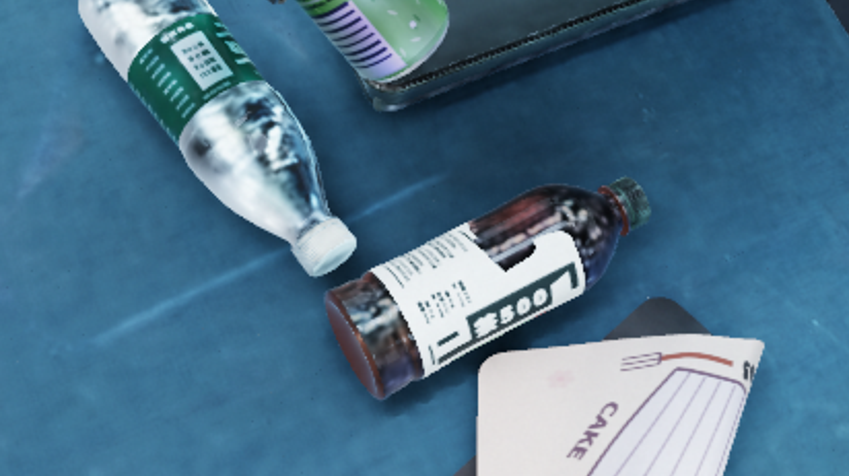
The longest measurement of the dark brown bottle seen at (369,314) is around 18.0 centimetres.
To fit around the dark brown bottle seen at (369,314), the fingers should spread 6.3 centimetres.
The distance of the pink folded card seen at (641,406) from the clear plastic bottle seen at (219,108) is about 28.6 centimetres.
